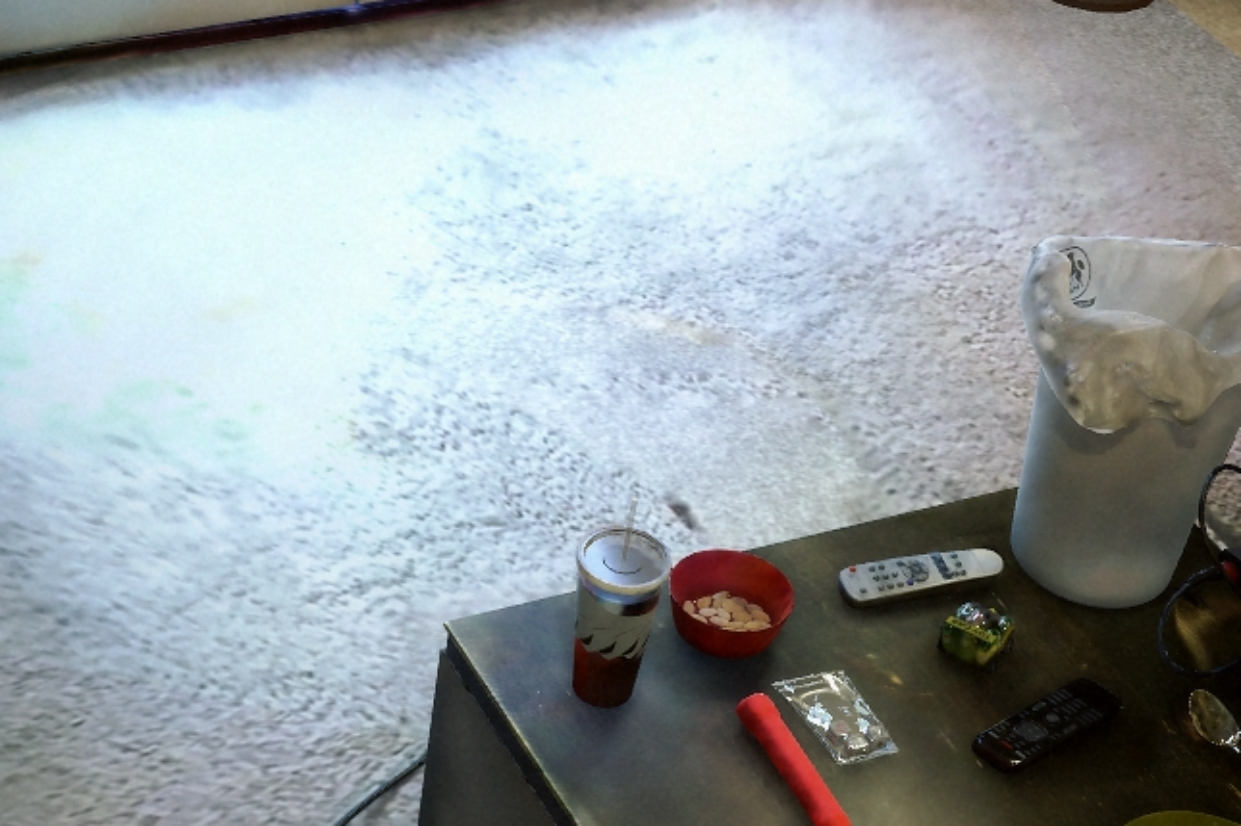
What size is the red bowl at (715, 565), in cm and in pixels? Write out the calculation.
Real span ≈ 11.9 cm
Opposite edges: (670, 603), (793, 603)
Span in the image = 793 - 670 = 123 px
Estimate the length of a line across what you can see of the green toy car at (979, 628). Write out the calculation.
Real span ≈ 5.6 cm
Opposite edges: (963, 661), (990, 608)
Span in the image = sqrt((990 - 963)^2 + (661 - 608)^2) = 59 px
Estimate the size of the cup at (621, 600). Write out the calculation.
Real span ≈ 16.9 cm
Opposite edges: (620, 704), (623, 524)
Span in the image = sqrt((623 - 620)^2 + (704 - 524)^2) = 180 px
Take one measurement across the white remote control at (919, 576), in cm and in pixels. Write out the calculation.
Real span ≈ 17.0 cm
Opposite edges: (838, 590), (1003, 563)
Span in the image = sqrt((1003 - 838)^2 + (590 - 563)^2) = 167 px
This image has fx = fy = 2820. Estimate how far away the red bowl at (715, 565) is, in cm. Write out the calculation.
Distance from the camera = focal length * real span / span in the image = 2820 * 11.9 / 123 = 272.8 cm
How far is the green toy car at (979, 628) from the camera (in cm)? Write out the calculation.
Distance from the camera = focal length * real span / span in the image = 2820 * 5.6 / 59 = 267.7 cm
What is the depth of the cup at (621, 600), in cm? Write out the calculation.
Distance from the camera = focal length * real span / span in the image = 2820 * 16.9 / 180 = 264.8 cm
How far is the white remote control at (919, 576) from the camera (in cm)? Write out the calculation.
Distance from the camera = focal length * real span / span in the image = 2820 * 17.0 / 167 = 287.1 cm
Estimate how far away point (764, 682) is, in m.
2.591
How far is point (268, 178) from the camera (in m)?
3.891
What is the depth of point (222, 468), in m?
3.376
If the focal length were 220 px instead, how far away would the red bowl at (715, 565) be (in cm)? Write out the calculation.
Distance from the camera = focal length * real span / span in the image = 220 * 11.9 / 123 = 21.3 cm
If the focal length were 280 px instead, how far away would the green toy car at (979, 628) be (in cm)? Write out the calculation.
Distance from the camera = focal length * real span / span in the image = 280 * 5.6 / 59 = 26.6 cm
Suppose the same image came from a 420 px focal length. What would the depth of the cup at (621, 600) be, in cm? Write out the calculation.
Distance from the camera = focal length * real span / span in the image = 420 * 16.9 / 180 = 39.4 cm
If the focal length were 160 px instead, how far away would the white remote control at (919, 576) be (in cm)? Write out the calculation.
Distance from the camera = focal length * real span / span in the image = 160 * 17.0 / 167 = 16.3 cm
